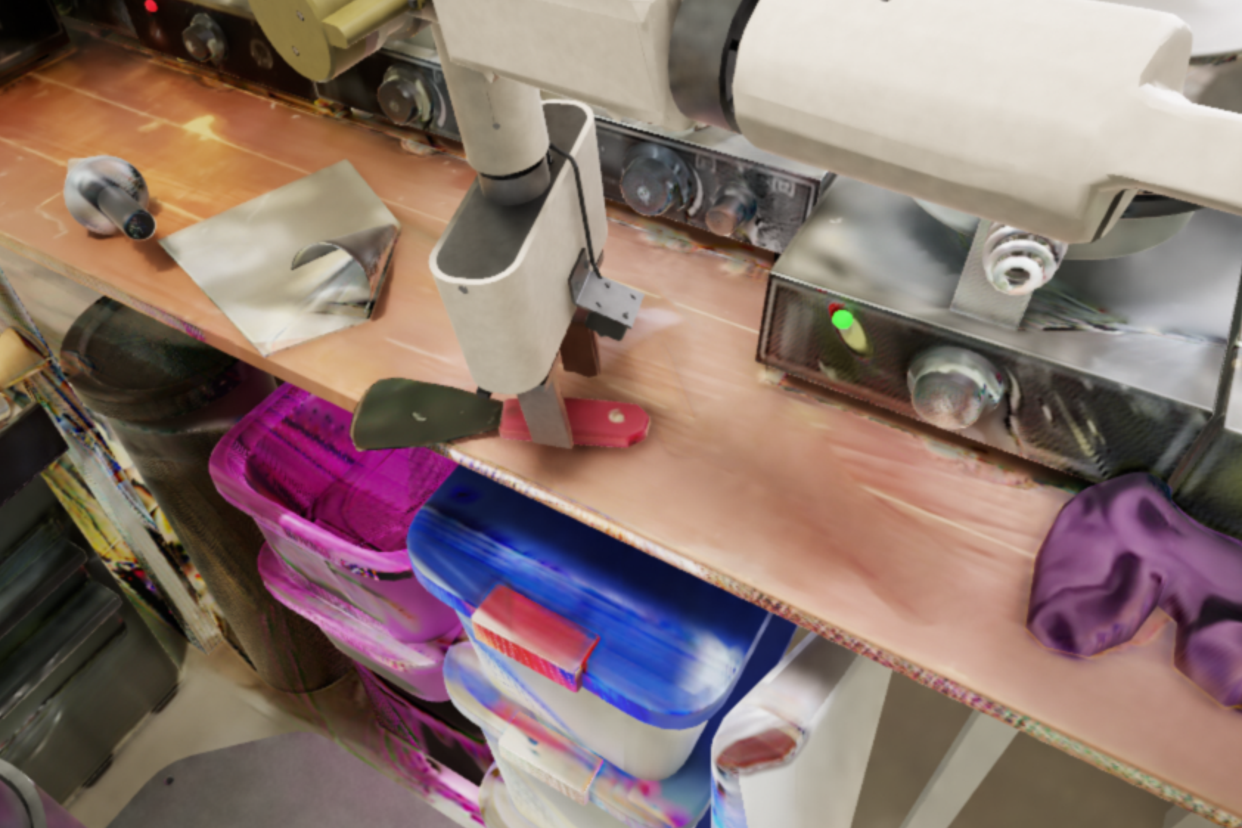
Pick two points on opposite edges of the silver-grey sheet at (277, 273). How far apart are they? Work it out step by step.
Physical span ~ 16.3 cm
Edge pixels: (212, 302), (397, 222)
Span in pixels = sqrt((397 - 212)**2 + (302 - 222)**2) = 202 px
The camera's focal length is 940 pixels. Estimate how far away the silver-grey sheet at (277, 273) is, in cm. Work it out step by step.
Depth = focal length * physical span / span in pixels = 940 * 16.3 / 202 = 75.9 cm
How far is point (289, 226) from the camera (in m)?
0.807
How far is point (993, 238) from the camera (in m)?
0.384
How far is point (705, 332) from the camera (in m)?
0.700
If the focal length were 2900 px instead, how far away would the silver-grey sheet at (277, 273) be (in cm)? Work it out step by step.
Depth = focal length * physical span / span in pixels = 2900 * 16.3 / 202 = 234.0 cm
